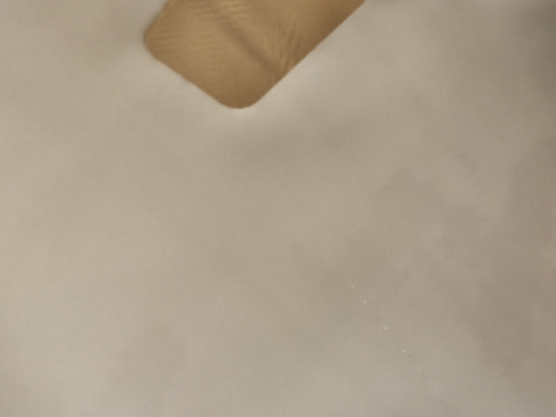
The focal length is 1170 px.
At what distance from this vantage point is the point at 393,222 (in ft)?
0.269

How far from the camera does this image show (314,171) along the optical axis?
3.27 inches

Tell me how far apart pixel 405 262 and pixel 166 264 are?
0.054ft

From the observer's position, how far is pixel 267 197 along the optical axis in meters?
0.082

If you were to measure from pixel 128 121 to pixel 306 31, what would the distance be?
4.4 cm

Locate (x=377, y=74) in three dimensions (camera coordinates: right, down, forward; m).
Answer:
(0.007, -0.010, 0.086)

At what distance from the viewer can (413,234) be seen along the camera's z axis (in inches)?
3.21

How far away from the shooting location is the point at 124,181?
0.083 m

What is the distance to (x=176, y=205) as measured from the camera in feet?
0.269

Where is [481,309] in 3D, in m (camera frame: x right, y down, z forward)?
(0.014, 0.007, 0.080)

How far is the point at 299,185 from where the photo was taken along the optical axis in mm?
83

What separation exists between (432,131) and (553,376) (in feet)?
0.064

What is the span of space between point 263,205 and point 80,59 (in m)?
0.017

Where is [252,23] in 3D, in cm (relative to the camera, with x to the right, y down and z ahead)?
(-0.3, -2.0, 12.4)

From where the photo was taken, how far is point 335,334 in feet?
0.260

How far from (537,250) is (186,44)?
0.055m

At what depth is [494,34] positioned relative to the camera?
8.7 cm
